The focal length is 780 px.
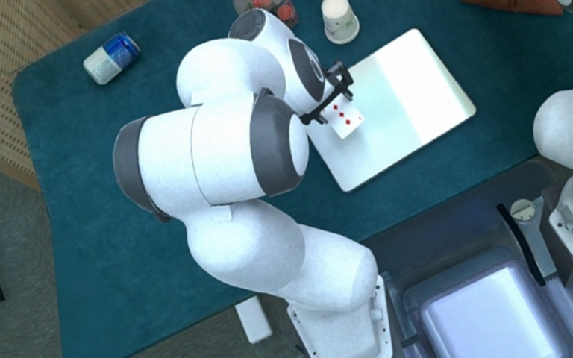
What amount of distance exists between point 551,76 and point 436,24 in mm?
249

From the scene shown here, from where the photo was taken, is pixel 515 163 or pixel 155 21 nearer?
pixel 515 163

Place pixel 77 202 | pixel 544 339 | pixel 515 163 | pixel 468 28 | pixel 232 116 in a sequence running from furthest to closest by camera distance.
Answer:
pixel 77 202, pixel 468 28, pixel 515 163, pixel 544 339, pixel 232 116

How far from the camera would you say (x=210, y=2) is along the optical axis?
68.12 inches

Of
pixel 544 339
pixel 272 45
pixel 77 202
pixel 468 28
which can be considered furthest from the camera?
pixel 77 202

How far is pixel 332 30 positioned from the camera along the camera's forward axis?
158.5 centimetres

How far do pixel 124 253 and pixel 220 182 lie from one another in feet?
2.754

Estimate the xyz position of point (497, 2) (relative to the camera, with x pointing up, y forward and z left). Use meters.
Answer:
(0.348, 1.542, -0.415)

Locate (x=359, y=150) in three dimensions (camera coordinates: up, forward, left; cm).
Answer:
(5.6, 153.2, -14.2)

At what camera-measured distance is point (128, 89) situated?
171.9cm

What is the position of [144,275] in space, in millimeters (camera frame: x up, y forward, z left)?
(-195, 1577, 287)

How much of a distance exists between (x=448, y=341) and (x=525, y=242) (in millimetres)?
451

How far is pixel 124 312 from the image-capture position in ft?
5.131

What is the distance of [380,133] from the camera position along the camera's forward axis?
5.023 feet

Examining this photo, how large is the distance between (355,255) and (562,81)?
0.646 meters

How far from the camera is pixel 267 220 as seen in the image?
2.928 ft

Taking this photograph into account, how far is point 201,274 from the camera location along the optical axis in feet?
5.073

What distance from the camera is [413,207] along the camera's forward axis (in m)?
1.476

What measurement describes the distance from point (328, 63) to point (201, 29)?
0.307m

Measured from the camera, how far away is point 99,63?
5.516 feet

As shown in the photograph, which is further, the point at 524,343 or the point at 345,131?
the point at 345,131

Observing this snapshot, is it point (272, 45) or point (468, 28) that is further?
point (468, 28)

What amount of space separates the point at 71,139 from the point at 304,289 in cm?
83.7
